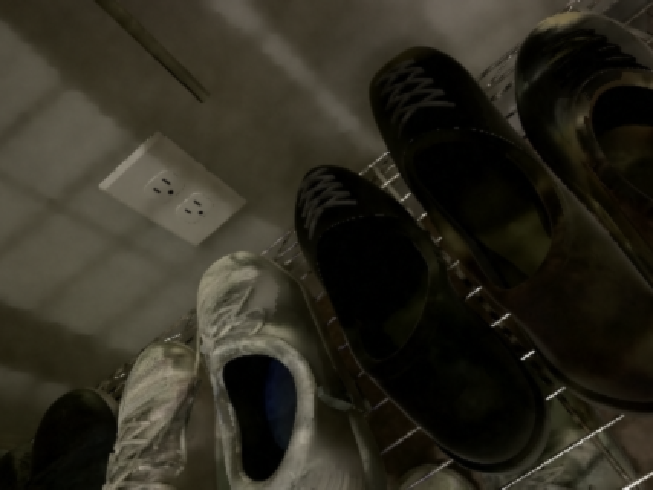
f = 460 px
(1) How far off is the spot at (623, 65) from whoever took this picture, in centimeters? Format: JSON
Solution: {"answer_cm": 26.3}
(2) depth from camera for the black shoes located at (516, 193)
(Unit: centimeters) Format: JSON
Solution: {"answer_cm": 32.6}
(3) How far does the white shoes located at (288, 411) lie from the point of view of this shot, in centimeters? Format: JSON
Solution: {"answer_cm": 35.9}
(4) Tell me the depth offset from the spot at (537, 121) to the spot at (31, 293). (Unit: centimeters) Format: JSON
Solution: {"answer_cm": 13.4}
